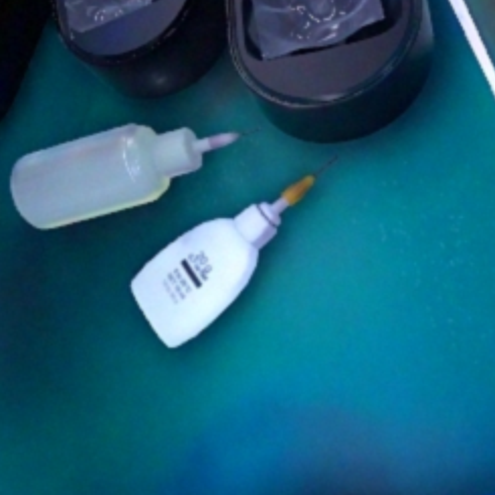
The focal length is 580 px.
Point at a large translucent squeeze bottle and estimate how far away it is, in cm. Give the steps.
Pixel: (116, 154)
Endpoints: (14, 197), (153, 159)
Size in the image = √((153 − 14)² + (197 − 159)²) = 144 px
Real size ≈ 7.5 cm
Distance from the camera = focal length × real size ÷ size in the image = 580 × 7.5 ÷ 144 = 30.2 cm
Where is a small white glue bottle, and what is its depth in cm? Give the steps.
Pixel: (194, 298)
Endpoints: (147, 320), (242, 238)
Size in the image = √((242 − 147)² + (320 − 238)²) = 125 px
Real size ≈ 6.1 cm
Distance from the camera = focal length × real size ÷ size in the image = 580 × 6.1 ÷ 125 = 28.3 cm
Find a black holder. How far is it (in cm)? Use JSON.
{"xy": [124, 21], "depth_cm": 29.4}
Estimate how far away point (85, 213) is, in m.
0.295
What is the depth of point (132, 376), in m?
0.292
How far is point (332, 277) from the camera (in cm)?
27.0
